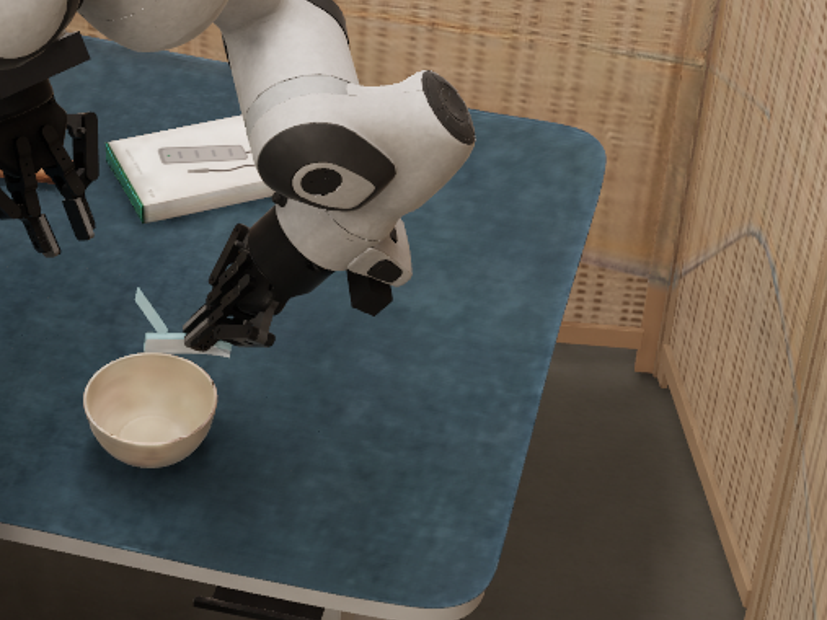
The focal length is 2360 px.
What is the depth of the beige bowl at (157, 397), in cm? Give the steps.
Real span ≈ 11.4 cm
Edges: (85, 410), (215, 410)
Span in the image = 215 - 85 = 130 px
Distance = focal length × real span / span in the image = 2360 × 11.4 / 130 = 207.0 cm
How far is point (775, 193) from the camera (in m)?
2.72
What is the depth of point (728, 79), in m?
2.88
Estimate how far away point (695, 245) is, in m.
3.07
